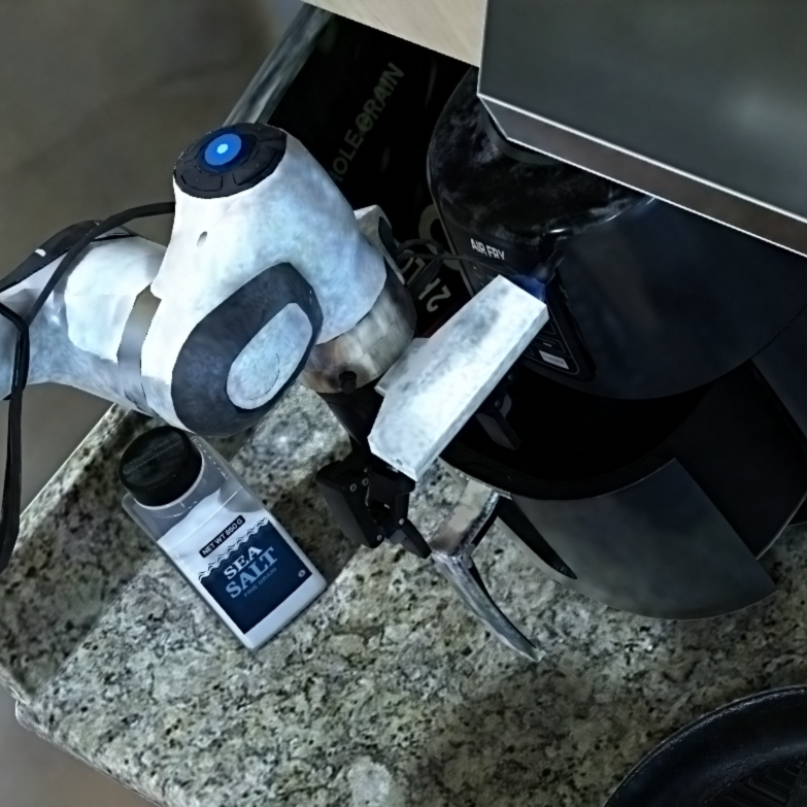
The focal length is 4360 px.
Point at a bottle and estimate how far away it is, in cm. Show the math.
Pixel: (229, 570)
Opposite edges: (183, 578), (266, 507)
Size in pixels = √((266 - 183)² + (578 - 507)²) = 109 px
Physical size ≈ 7.4 cm
Depth = focal length × physical size / size in pixels = 4360 × 7.4 / 109 = 296.0 cm
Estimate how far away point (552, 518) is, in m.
2.778
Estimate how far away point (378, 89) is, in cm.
292.7
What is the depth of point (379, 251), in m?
2.632
